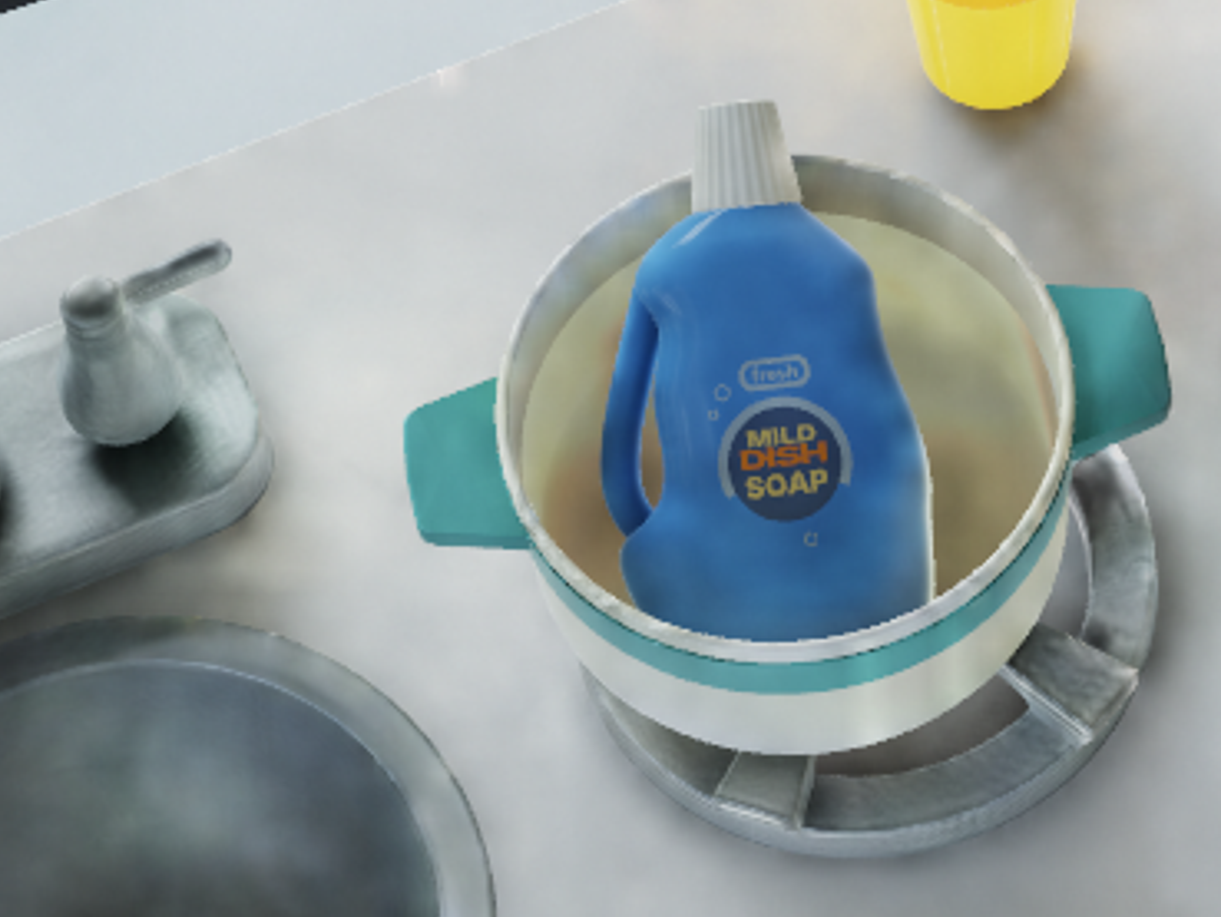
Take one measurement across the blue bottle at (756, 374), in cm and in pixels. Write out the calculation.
Physical size ≈ 6.2 cm
Edge pixels: (605, 409), (886, 345)
Apparent size = √((886 - 605)² + (409 - 345)²) = 288 px
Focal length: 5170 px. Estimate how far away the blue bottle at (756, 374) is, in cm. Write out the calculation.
Depth = focal length × physical size / apparent size = 5170 × 6.2 / 288 = 111.3 cm
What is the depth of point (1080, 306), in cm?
111.3
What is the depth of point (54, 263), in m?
1.233
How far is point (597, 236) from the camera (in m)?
1.125
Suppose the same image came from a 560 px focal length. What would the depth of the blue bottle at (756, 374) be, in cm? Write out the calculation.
Depth = focal length × physical size / apparent size = 560 × 6.2 / 288 = 12.1 cm
